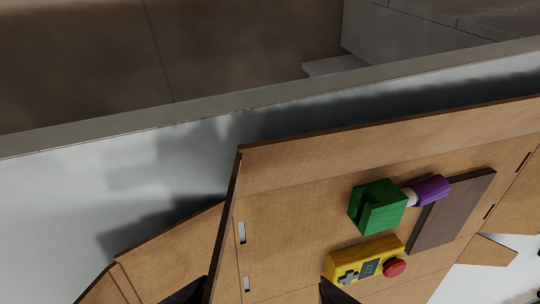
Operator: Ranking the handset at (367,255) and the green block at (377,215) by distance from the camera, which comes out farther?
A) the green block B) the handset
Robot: B)
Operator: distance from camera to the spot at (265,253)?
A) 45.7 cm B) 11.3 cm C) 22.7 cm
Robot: C)
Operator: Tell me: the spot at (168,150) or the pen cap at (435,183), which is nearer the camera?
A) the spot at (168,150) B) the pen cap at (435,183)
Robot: A)
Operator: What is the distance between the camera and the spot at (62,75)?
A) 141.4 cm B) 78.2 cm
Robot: B)
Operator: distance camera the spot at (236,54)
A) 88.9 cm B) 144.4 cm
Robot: A)
